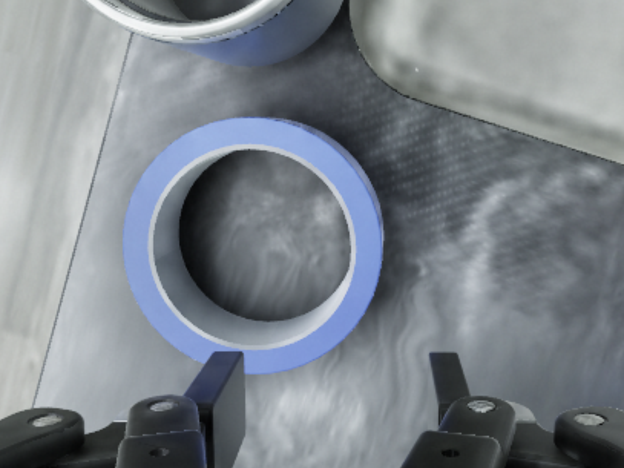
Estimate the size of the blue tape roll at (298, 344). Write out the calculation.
True size ≈ 10.5 cm
Edges: (123, 245), (383, 245)
Size in pixels = 383 − 123 = 260 px
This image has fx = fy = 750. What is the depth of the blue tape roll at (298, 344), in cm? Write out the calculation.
Distance = focal length × true size ÷ size in pixels = 750 × 10.5 ÷ 260 = 30.3 cm
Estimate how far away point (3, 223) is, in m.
1.235
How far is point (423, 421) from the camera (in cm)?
34.8
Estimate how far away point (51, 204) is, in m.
1.229
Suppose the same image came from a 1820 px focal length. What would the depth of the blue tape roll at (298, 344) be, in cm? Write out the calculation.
Distance = focal length × true size ÷ size in pixels = 1820 × 10.5 ÷ 260 = 73.5 cm
